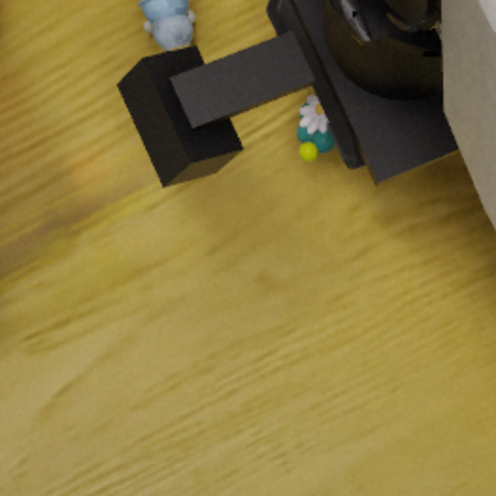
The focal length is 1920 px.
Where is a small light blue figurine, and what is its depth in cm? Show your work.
Location: (176, 19)
Endpoints: (145, 18), (188, 8)
Apparent size = √((188 − 145)² + (18 − 8)²) = 44 px
Real size ≈ 1.9 cm
Distance = focal length × real size / apparent size = 1920 × 1.9 / 44 = 82.9 cm
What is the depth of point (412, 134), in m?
0.705
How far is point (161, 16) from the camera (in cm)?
81.2
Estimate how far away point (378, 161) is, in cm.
70.1
